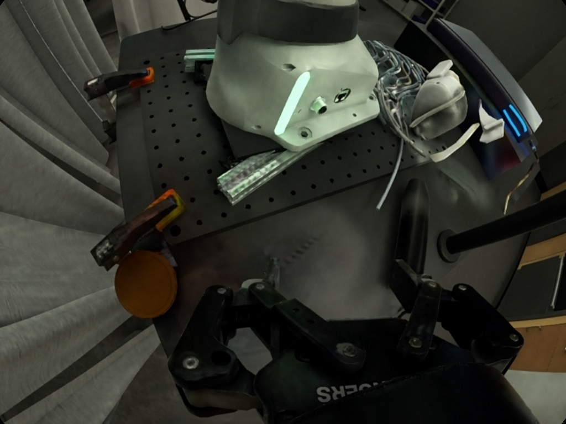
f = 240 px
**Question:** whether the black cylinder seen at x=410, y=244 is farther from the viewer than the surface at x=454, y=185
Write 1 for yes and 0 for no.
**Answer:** 0

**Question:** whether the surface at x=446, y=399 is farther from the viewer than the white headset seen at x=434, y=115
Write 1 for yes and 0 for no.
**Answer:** 0

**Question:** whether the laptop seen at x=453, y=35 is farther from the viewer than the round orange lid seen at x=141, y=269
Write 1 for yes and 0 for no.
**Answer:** 1

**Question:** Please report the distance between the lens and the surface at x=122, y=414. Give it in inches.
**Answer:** Its depth is about 26.3 inches.

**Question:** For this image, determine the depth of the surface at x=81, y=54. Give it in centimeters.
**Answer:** The surface at x=81, y=54 sits about 68.2 centimeters away.

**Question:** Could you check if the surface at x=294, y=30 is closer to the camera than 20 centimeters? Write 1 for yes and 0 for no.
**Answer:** 1

